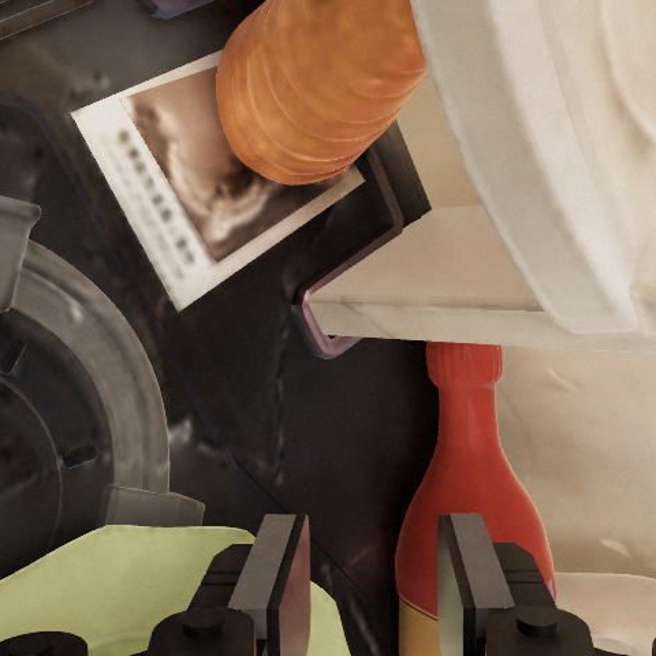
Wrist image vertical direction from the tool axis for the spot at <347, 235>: Up.
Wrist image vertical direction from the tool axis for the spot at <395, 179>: Up.
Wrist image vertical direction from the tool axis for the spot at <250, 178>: Up.
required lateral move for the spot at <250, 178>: Left.
